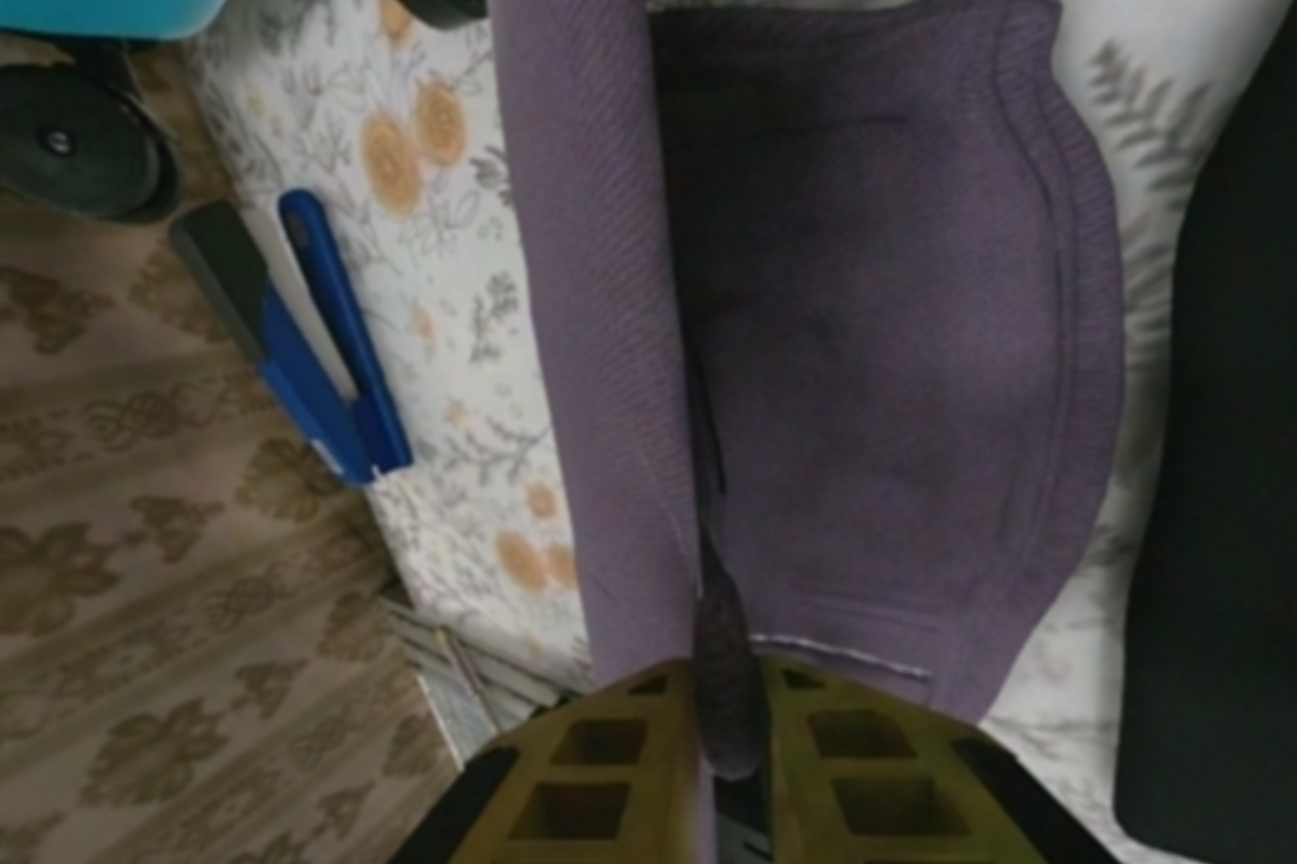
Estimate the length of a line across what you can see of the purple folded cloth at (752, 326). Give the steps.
Physical size ≈ 12.3 cm
Opposite edges: (539, 361), (1122, 268)
Apparent size = √((1122 − 539)² + (361 − 268)²) = 590 px
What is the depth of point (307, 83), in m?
0.226
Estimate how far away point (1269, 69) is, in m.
0.079
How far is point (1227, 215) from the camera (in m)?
0.085
